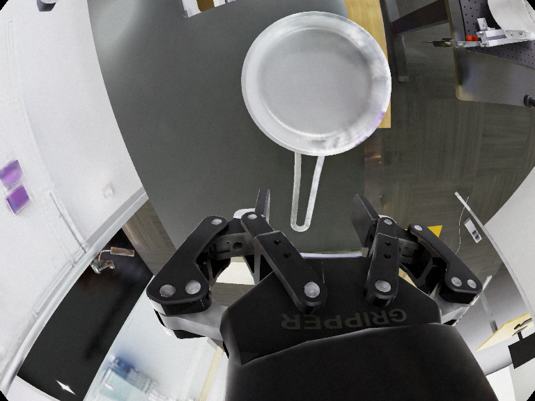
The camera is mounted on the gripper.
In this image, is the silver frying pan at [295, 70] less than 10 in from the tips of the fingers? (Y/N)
Y

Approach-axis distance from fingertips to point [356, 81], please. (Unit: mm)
Looks like 53 mm.

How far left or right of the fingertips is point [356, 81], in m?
Around 0.044 m to the right.

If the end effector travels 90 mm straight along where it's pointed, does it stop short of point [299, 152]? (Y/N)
N

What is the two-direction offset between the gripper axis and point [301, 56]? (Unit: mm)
It's 4 mm to the left and 111 mm up in the gripper's frame.

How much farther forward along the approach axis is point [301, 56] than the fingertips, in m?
Roughly 0.056 m ahead of the tips.

